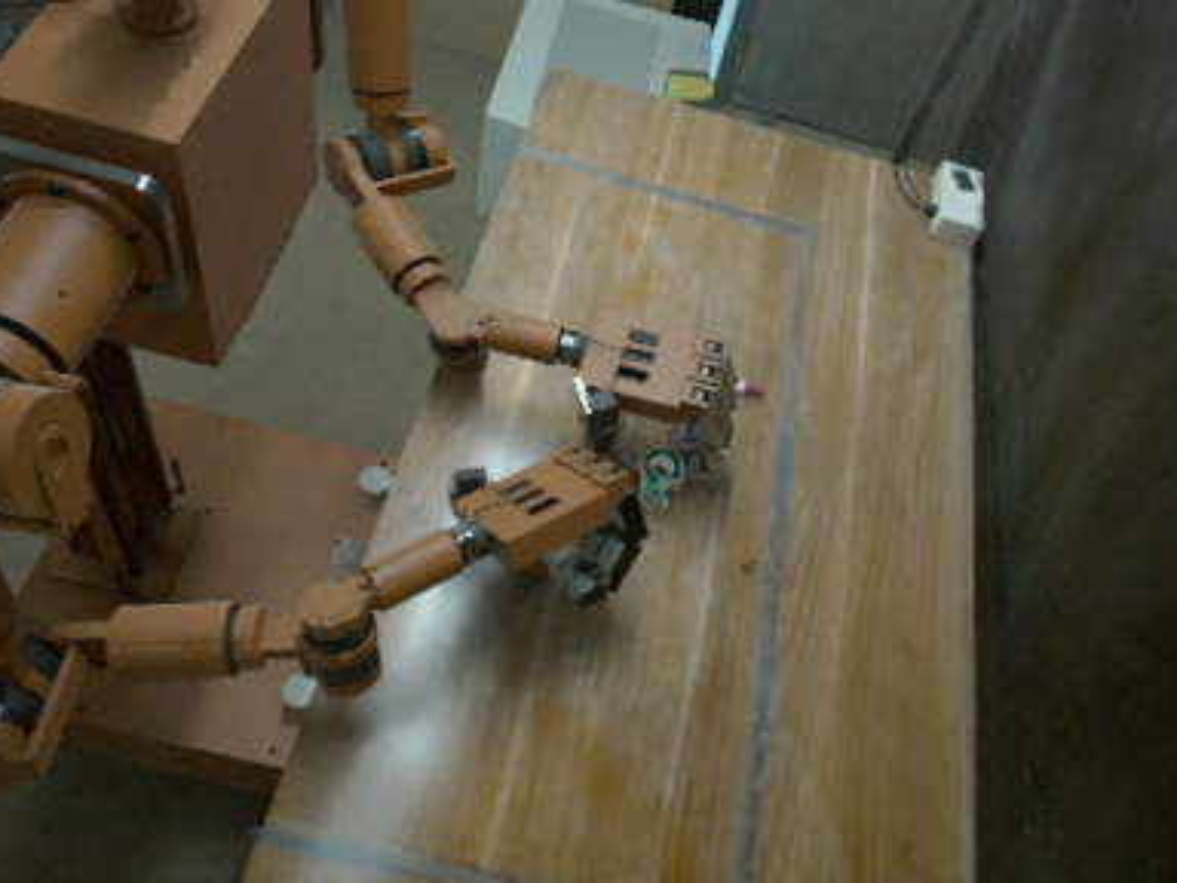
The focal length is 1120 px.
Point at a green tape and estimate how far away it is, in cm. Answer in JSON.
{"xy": [648, 485], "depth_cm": 136.8}
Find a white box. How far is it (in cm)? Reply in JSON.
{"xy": [963, 182], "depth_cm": 180.8}
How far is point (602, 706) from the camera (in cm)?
123.0
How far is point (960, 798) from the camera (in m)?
1.26
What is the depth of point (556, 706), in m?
1.22
